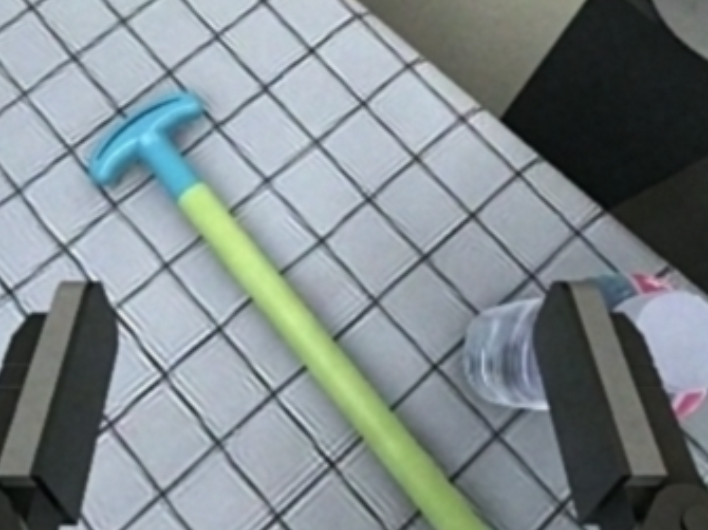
In this image, point (168, 155) is behind point (632, 482) by roughly 27.2 cm.
The distance from the camera to point (590, 123) comes out to 57.7 cm.
The segment joining point (632, 482) and point (468, 341) has a length of 26.7 cm.
The distance from point (1, 410) to point (506, 383) is 24.0 cm.
